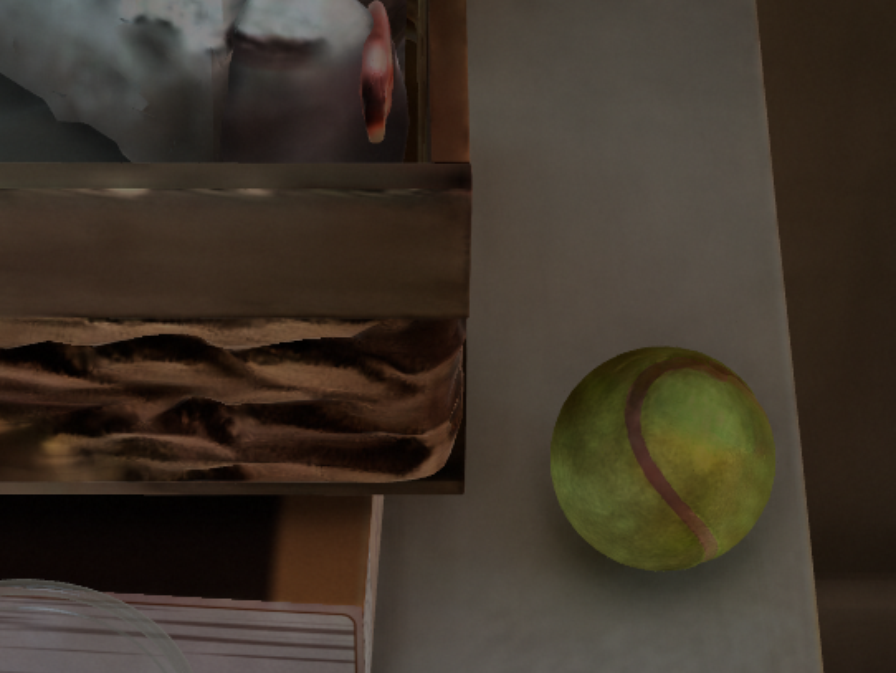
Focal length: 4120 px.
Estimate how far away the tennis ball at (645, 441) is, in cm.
114.8
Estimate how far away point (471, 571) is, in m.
1.177
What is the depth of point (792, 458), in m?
1.206
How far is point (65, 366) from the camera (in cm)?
106.9
